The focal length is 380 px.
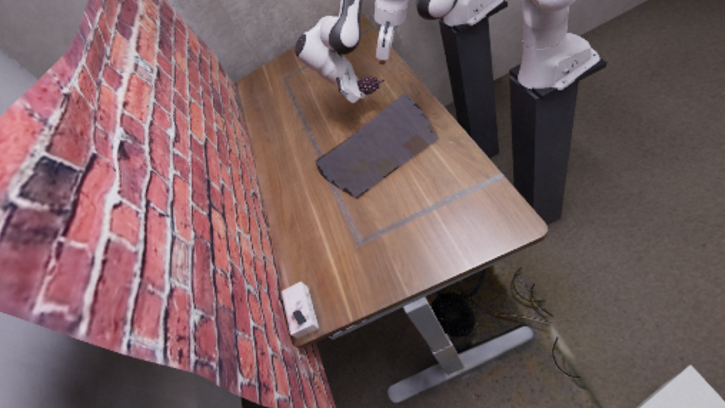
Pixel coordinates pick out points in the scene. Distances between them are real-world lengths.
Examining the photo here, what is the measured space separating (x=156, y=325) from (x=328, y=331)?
1.784ft

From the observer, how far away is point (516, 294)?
1836 millimetres

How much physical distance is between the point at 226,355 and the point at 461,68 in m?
1.50

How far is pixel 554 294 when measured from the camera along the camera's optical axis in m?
1.79

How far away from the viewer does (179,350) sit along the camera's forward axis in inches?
24.54

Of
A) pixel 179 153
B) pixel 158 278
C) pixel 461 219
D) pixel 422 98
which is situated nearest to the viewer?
pixel 158 278

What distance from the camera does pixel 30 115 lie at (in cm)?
53.2

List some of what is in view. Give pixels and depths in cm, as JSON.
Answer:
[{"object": "white power strip box", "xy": [295, 304], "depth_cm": 108.8}]

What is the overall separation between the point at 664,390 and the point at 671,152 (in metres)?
1.19

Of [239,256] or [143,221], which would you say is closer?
[143,221]

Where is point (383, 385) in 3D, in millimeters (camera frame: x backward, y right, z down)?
(-1777, 74, 824)

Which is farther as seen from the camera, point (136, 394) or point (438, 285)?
point (136, 394)

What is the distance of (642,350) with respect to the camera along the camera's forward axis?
160.2cm

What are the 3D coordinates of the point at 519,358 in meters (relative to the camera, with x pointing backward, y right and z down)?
(-1.694, 0.623, 0.638)

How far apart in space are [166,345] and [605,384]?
1.61m

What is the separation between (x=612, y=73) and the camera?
92.07 inches

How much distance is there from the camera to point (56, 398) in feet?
3.44

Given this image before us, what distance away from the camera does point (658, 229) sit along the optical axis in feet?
5.97
